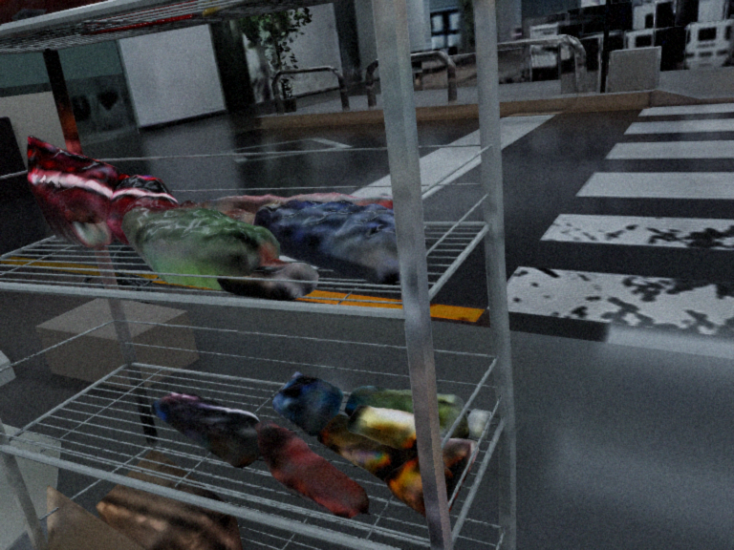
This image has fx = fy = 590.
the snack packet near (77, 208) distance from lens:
78.2cm
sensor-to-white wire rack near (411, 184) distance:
43.5cm
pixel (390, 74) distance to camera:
41.0cm
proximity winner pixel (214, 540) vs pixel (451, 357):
Pixel (214, 540)
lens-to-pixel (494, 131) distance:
64.6cm
